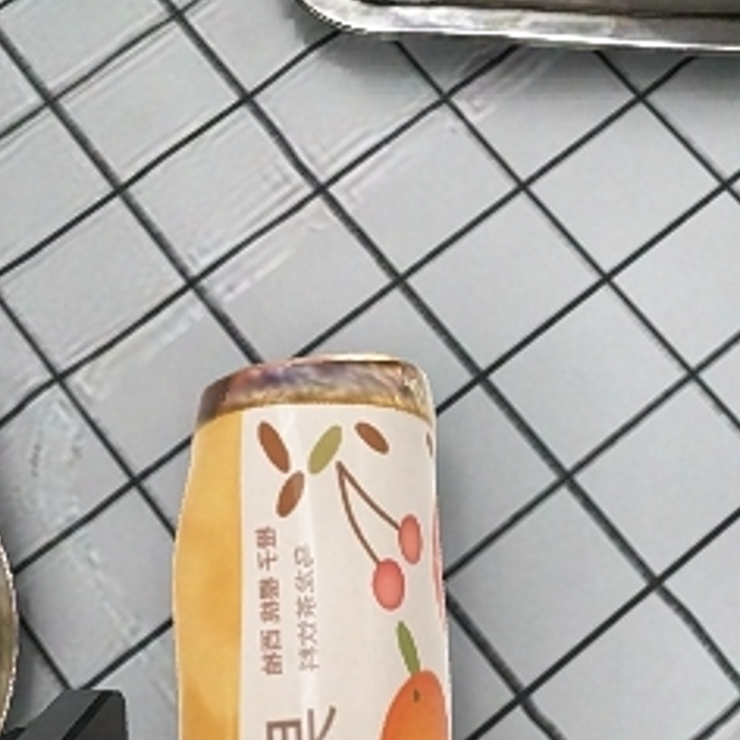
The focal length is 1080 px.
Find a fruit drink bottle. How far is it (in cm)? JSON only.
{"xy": [327, 456], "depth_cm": 24.0}
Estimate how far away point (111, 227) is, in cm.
32.1
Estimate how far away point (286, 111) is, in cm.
32.9
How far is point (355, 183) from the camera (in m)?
0.324
